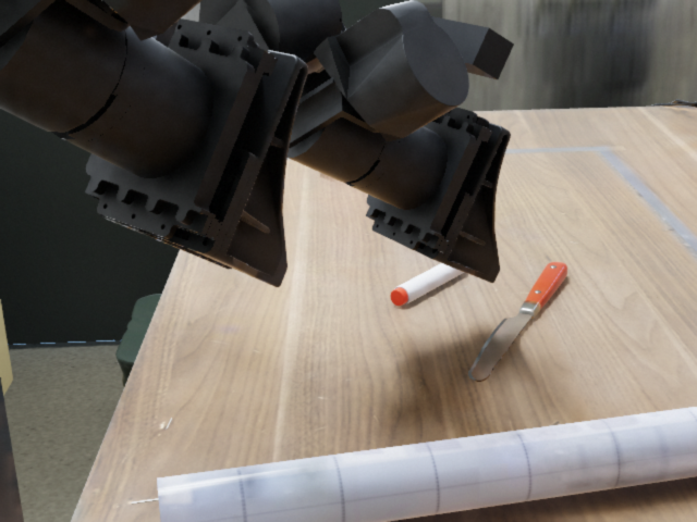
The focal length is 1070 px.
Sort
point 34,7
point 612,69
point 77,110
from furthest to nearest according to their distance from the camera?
point 612,69
point 77,110
point 34,7

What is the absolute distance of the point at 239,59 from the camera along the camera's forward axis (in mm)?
473

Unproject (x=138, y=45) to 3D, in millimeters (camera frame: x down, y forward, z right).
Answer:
(-88, 437, -86)

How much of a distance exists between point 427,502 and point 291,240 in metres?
0.473

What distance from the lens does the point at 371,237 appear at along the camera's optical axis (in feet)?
3.288

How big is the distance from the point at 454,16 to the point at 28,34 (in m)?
2.279

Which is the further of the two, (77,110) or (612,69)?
(612,69)

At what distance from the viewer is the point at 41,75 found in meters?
0.401

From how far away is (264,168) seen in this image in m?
0.515

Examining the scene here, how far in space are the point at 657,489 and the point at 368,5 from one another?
2.085 meters

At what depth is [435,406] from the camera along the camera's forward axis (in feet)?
2.275

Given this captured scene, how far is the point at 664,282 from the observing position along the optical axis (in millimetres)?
879

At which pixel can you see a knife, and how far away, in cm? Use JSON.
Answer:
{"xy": [511, 324], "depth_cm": 80.1}

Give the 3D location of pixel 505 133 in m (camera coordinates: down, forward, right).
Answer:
(-0.086, 0.716, 0.106)

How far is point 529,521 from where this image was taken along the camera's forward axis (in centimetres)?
57.1

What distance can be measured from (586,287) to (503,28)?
71.84 inches

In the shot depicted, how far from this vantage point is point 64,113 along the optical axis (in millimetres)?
421

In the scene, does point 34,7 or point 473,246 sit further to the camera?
point 473,246
